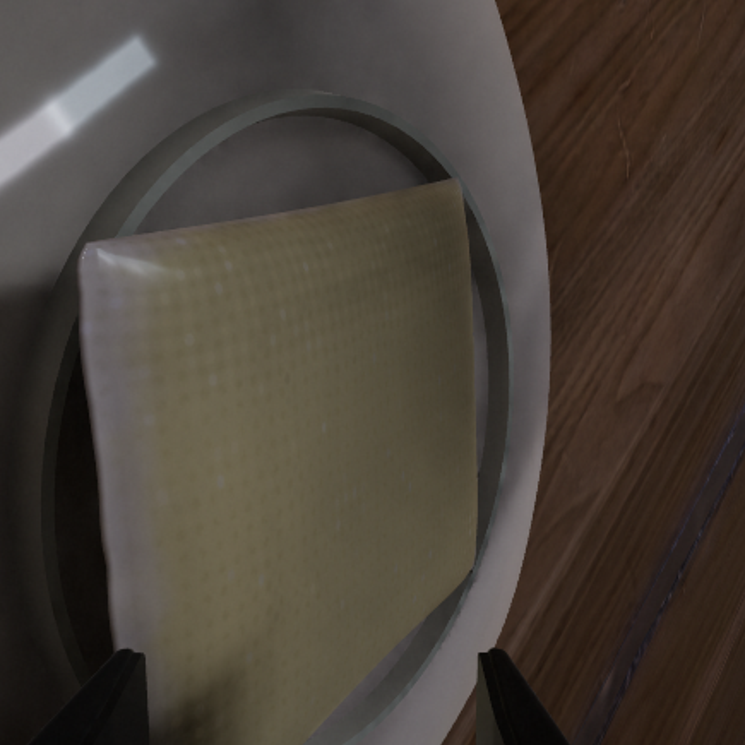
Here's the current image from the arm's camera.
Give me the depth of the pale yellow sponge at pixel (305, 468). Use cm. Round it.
About 13 centimetres.

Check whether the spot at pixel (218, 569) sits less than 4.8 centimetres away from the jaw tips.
Yes.

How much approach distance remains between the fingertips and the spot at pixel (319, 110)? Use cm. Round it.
About 7 centimetres.

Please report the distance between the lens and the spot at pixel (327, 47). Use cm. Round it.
About 17 centimetres.

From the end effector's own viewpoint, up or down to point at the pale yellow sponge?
Up.

